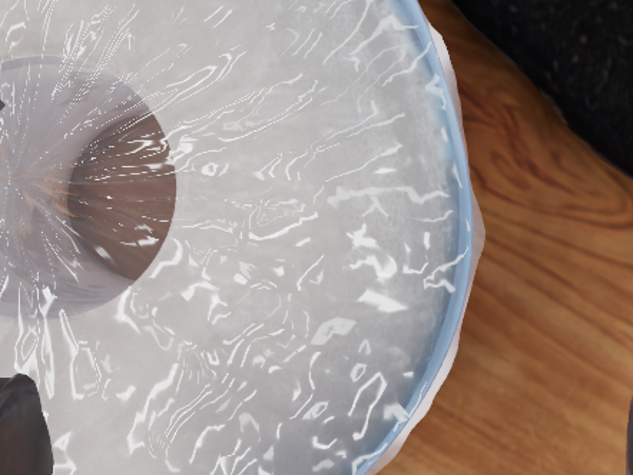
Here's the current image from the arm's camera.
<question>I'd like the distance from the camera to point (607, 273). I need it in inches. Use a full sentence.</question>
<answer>In camera coordinates, point (607, 273) has a depth of 11.2 inches.</answer>
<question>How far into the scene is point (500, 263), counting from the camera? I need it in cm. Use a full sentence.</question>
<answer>Measured from the camera, point (500, 263) is 28.6 centimetres away.</answer>
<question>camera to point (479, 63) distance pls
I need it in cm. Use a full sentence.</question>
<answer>In this image, the depth of point (479, 63) is roughly 28.6 centimetres.</answer>
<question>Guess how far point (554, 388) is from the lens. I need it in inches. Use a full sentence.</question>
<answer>The depth of point (554, 388) is 11.3 inches.</answer>
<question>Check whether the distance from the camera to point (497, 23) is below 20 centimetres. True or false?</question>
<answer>false</answer>
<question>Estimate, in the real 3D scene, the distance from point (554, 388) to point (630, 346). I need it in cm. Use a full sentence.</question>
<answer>As the crow flies, point (554, 388) to point (630, 346) is 1.8 centimetres.</answer>
